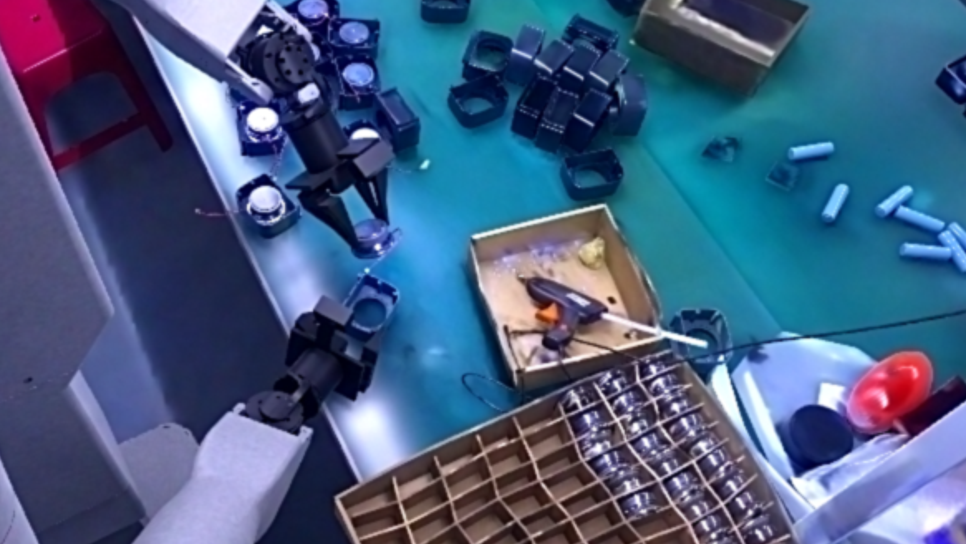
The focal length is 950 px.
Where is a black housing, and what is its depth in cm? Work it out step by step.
Pixel: (391, 106)
Edge pixels: (376, 92), (414, 145)
Size in pixels = sqrt((414 - 376)^2 + (145 - 92)^2) = 65 px
Actual size ≈ 9.3 cm
Depth = focal length * actual size / size in pixels = 950 * 9.3 / 65 = 135.9 cm
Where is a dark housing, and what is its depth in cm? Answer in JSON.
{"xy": [632, 88], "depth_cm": 136.7}
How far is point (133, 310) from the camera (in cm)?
212.1
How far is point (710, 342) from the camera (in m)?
1.27
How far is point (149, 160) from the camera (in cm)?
231.4
